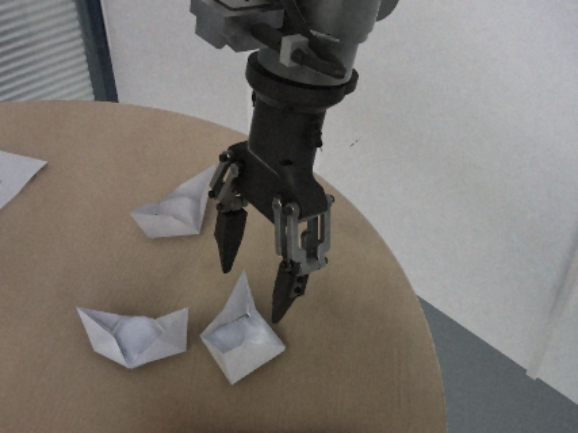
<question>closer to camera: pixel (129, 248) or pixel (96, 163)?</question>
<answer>Pixel (129, 248) is nearer the lens.</answer>
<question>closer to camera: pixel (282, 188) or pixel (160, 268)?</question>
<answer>Pixel (282, 188) is nearer the lens.</answer>
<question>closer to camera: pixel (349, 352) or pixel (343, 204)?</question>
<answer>Pixel (349, 352) is nearer the lens.</answer>
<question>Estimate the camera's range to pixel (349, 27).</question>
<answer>That's 40.2 centimetres.</answer>
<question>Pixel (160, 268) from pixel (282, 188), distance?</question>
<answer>About 22.9 centimetres.</answer>
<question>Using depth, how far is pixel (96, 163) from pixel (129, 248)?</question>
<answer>That's roughly 15.4 centimetres.</answer>
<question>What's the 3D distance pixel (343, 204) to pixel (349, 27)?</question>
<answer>I'd say 34.6 centimetres.</answer>
